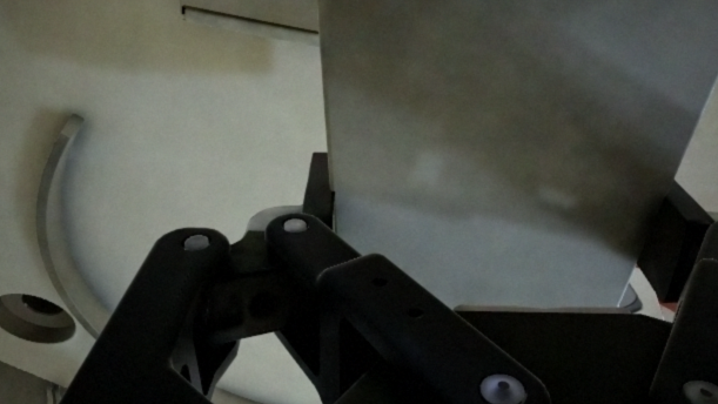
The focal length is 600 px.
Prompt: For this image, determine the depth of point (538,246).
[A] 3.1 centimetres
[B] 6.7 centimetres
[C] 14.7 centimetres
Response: C

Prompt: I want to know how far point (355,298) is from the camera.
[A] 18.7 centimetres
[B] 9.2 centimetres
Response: B

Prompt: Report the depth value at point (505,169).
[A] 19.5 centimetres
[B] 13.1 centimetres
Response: B

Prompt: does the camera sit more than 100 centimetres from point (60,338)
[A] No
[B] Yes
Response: A

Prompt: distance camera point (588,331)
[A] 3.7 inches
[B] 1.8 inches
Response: A

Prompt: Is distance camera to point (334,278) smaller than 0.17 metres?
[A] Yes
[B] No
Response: A

